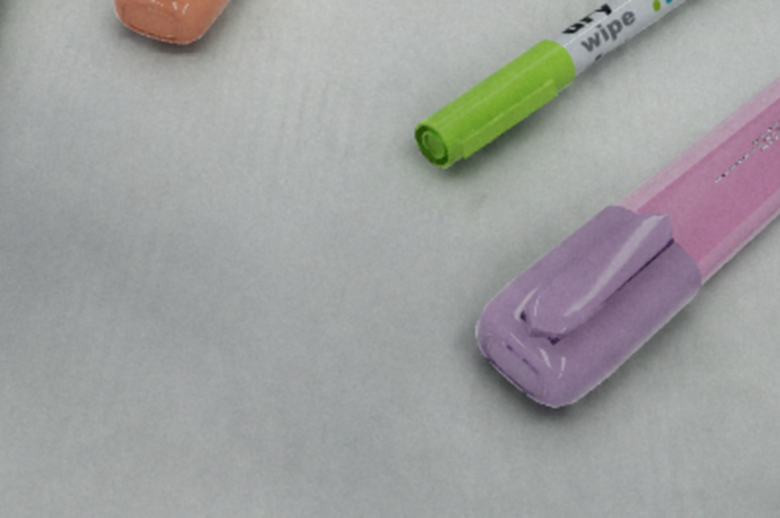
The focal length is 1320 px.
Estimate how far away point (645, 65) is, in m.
0.332
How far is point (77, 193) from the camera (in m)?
0.306
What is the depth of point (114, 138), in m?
0.317
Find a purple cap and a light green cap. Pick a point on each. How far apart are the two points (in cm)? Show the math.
Purple cap: pixel (564, 307), depth ≈ 25.9 cm
Light green cap: pixel (541, 85), depth ≈ 31.0 cm
Difference across the image ≈ 4.5 cm
Depth difference = 31.0 - 25.9 = 5.1 cm
Straight-line distance = √(difference across the image² + depth difference²) = √(4.5² + 5.1²) = 6.8 cm
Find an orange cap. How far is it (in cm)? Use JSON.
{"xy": [185, 2], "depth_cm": 32.5}
